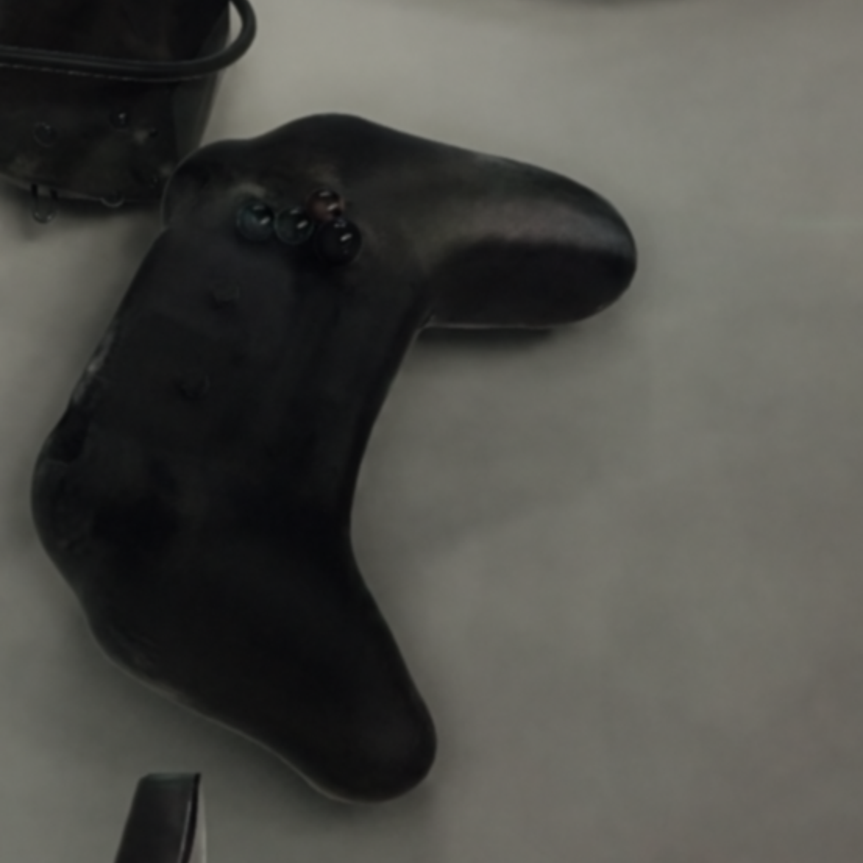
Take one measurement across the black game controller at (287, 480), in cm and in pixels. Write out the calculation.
True size ≈ 14.1 cm
Opposite edges: (193, 711), (429, 138)
Apparent size = √((429 - 193)² + (711 - 138)²) = 620 px
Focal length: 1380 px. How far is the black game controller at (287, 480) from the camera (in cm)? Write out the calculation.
Depth = focal length · true size / apparent size = 1380 · 14.1 / 620 = 31.4 cm
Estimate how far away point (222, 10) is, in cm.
35.1
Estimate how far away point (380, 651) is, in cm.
28.4
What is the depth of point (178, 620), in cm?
27.7
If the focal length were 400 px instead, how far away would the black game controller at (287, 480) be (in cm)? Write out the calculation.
Depth = focal length · true size / apparent size = 400 · 14.1 / 620 = 9.1 cm
